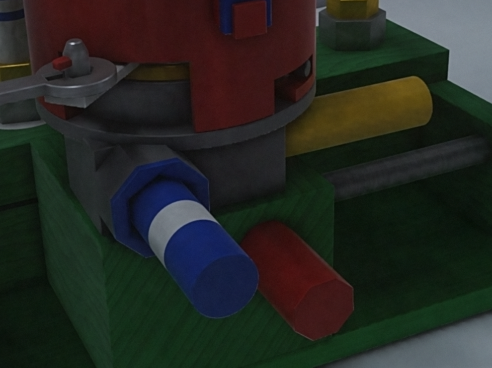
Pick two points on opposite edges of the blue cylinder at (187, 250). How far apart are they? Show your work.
Actual size ~ 1.6 cm
Edges: (166, 268), (220, 225)
Size in the image = sqrt((220 - 166)**2 + (268 - 225)**2) = 69 px
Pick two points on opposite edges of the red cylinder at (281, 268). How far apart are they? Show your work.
Actual size ~ 3.5 cm
Edges: (247, 235), (341, 326)
Size in the image = sqrt((341 - 247)**2 + (326 - 235)**2) = 131 px
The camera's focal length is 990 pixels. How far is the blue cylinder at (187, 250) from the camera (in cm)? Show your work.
Depth = focal length * actual size / size in the image = 990 * 1.6 / 69 = 23.0 cm
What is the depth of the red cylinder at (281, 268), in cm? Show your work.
Depth = focal length * actual size / size in the image = 990 * 3.5 / 131 = 26.5 cm
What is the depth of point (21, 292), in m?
0.329
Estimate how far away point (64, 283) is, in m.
0.310
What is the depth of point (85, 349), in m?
0.299
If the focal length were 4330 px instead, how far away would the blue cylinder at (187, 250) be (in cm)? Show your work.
Depth = focal length * actual size / size in the image = 4330 * 1.6 / 69 = 100.4 cm
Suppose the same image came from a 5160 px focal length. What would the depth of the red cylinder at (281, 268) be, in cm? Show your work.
Depth = focal length * actual size / size in the image = 5160 * 3.5 / 131 = 137.9 cm
